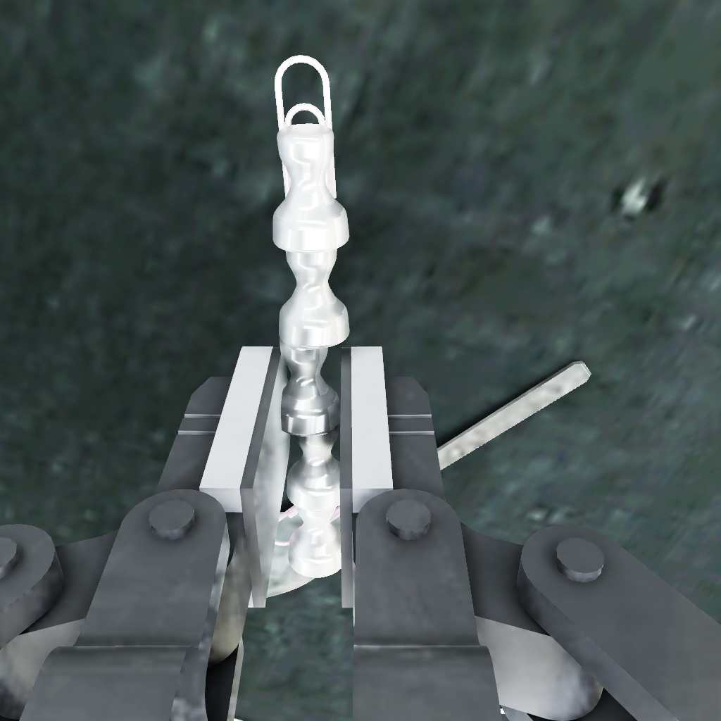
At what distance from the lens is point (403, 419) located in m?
0.11

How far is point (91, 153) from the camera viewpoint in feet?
0.51

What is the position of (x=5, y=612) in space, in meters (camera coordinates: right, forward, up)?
(-0.036, 0.075, -0.026)

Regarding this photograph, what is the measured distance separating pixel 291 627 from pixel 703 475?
130mm

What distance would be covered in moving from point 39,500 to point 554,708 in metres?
0.17

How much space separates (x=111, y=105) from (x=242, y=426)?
86mm

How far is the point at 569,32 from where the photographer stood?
14.3 centimetres

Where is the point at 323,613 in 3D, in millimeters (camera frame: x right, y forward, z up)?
(-11, 228, -79)

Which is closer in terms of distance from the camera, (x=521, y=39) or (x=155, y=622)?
(x=155, y=622)

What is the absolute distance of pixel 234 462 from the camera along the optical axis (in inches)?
3.74

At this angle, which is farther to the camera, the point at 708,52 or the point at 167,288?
the point at 167,288

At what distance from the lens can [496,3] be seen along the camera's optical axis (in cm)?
14.1

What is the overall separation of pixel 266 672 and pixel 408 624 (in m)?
0.19

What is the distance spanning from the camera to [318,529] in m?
0.13

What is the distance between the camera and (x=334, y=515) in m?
0.14

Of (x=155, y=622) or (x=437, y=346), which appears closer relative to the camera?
(x=155, y=622)

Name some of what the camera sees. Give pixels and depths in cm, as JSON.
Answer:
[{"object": "spoon", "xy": [546, 389], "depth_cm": 18.3}, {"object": "white paper clip", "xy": [319, 116], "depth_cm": 10.5}, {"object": "bulging rod", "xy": [317, 409], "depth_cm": 11.7}]

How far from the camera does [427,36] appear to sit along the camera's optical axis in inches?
5.67
